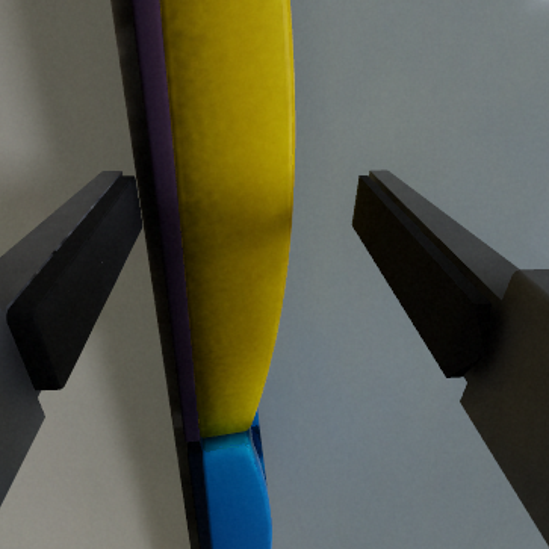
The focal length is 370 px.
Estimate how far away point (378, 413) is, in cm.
21.2
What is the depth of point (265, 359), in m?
0.101
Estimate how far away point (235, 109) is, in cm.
6.9
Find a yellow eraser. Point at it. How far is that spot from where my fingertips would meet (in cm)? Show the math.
Where the fingertips would meet: pixel (247, 199), depth: about 8.2 cm
Yellow eraser: pixel (214, 2), depth: about 6.1 cm
Forward = object depth - fingertip depth = 6.1 - 8.2 = -2.1 cm
Right of the fingertips: about -0.5 cm
Down from the fingertips: about -3.0 cm
Total distance = sqrt(forward^2 + right^2 + down^2) = sqrt((-2.1)^2 + (-0.5)^2 + (-3.0)^2) = 3.7 cm
